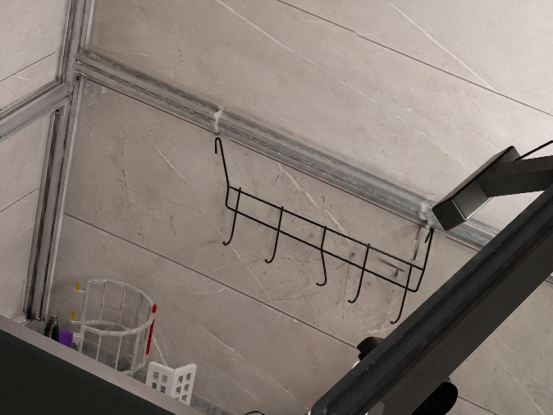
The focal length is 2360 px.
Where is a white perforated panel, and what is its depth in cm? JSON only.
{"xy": [172, 380], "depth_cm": 362.8}
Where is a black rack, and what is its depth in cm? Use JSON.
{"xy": [430, 242], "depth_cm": 347.2}
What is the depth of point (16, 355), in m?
2.20
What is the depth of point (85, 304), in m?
3.77
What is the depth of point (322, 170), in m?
3.51
